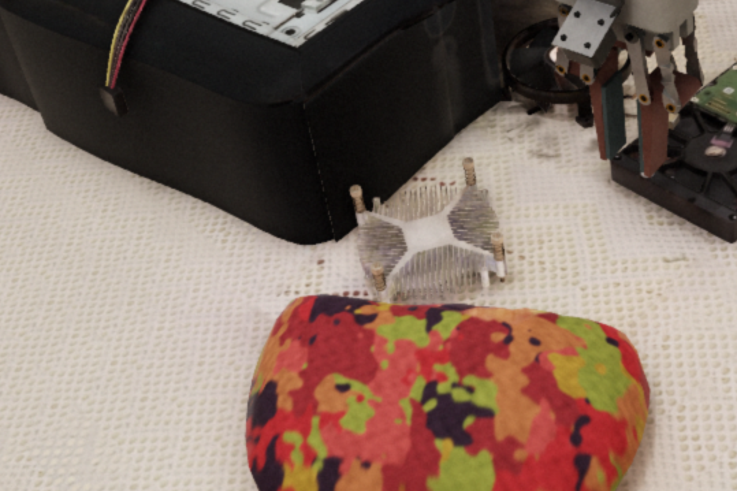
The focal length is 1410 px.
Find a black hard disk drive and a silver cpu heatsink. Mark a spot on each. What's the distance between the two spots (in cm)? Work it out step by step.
Black hard disk drive: pixel (722, 140), depth ≈ 92.9 cm
Silver cpu heatsink: pixel (438, 250), depth ≈ 88.1 cm
Difference across the image ≈ 20.0 cm
Depth difference = 92.9 − 88.1 = 4.8 cm
Total distance = √(difference across the image² + depth difference²) = √(20.0² + 4.8²) = 20.6 cm
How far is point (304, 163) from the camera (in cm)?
89.0
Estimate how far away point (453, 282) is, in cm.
85.8
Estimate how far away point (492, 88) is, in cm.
101.4
